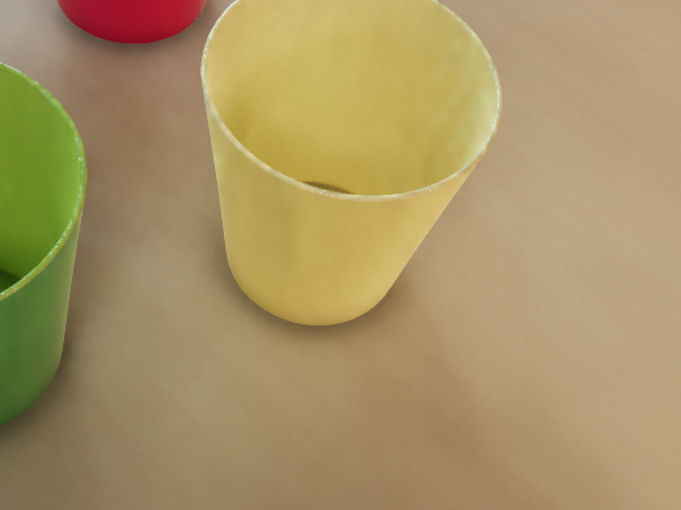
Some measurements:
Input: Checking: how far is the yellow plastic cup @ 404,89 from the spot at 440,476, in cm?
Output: Somewhere around 11.0 cm.
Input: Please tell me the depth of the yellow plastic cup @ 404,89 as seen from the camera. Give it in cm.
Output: The yellow plastic cup @ 404,89 sits about 29.7 cm away.
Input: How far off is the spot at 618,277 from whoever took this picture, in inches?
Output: The spot at 618,277 sits about 13.2 in away.
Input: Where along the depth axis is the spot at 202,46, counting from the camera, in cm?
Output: Depth: 36.3 cm.
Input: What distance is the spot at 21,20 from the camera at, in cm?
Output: About 35.7 cm.
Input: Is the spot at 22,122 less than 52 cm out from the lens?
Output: yes
